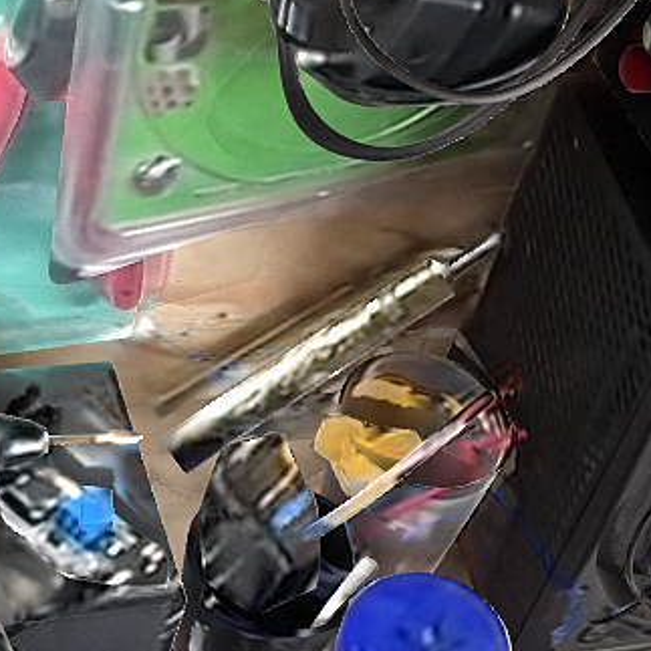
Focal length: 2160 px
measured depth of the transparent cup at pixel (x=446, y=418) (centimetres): 62.1
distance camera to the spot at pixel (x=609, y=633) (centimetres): 62.2
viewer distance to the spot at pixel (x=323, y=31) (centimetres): 47.3
